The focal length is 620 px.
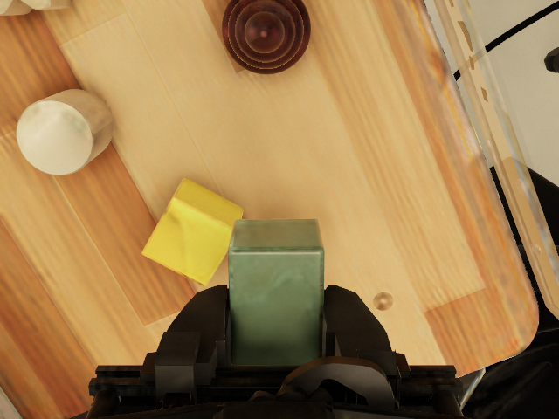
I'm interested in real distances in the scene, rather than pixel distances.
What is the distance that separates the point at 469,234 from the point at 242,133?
10.9 centimetres

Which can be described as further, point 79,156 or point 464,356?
point 464,356

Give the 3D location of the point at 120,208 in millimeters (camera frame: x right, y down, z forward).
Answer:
(-69, -1, 271)

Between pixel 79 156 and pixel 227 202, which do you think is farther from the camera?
pixel 227 202

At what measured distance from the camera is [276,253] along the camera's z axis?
18.8 cm

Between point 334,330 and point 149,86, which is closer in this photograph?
point 334,330

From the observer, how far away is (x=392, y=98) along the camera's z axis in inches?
10.10

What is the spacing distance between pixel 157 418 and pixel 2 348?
0.18 meters

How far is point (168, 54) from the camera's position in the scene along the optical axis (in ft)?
0.82

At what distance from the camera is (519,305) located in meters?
0.29

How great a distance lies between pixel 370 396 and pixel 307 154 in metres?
0.13

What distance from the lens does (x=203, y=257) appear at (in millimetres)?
248

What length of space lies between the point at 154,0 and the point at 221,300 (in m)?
0.12

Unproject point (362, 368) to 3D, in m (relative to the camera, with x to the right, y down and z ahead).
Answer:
(0.020, 0.039, 0.153)

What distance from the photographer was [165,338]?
0.555ft

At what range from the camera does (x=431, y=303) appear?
11.24 inches

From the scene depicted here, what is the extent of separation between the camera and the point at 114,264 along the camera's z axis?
0.916 ft
